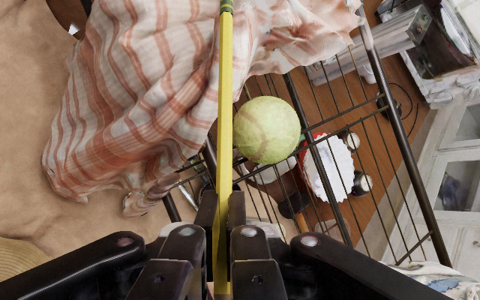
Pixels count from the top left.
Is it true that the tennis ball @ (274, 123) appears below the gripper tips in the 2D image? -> No.
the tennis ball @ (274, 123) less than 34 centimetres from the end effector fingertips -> Yes.
